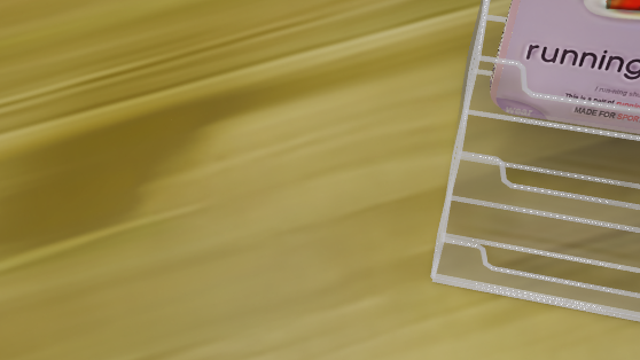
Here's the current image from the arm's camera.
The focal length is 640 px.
In camera coordinates, the surface at (21, 25) has a depth of 12.2 in.
The Euclidean distance from the surface at (267, 6) to the surface at (101, 312) measures 6.2 in.
In the comparison between the surface at (371, 240) and the surface at (267, 6), the closer to the camera is the surface at (371, 240).
The z-distance from the camera to the surface at (101, 312) is 10.0 in.
The camera sees the surface at (198, 173) at a depth of 10.8 in.
Seen from the camera, the surface at (415, 315) lies at a depth of 9.6 in.
